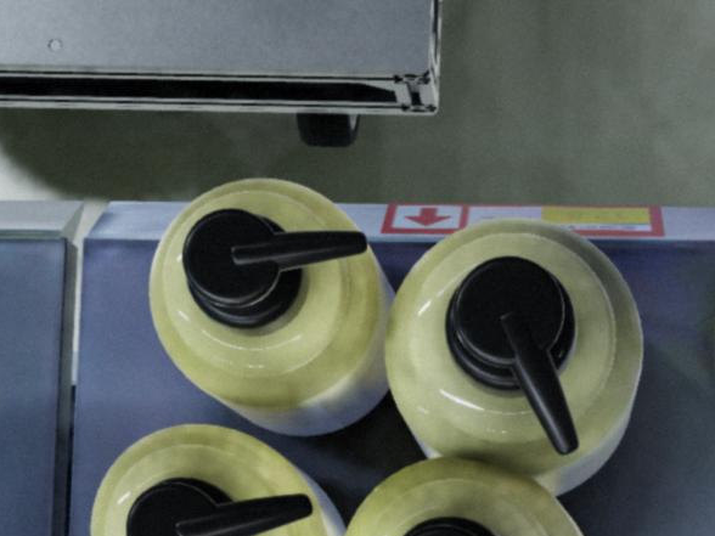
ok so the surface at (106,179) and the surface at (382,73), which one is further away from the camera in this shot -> surface at (106,179)
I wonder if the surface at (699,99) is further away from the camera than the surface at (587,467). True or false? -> true
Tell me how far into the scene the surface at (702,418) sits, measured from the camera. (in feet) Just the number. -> 2.8
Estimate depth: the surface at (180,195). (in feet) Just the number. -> 7.2
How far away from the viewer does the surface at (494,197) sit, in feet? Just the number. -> 7.1
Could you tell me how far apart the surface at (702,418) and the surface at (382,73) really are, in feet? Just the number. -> 3.0
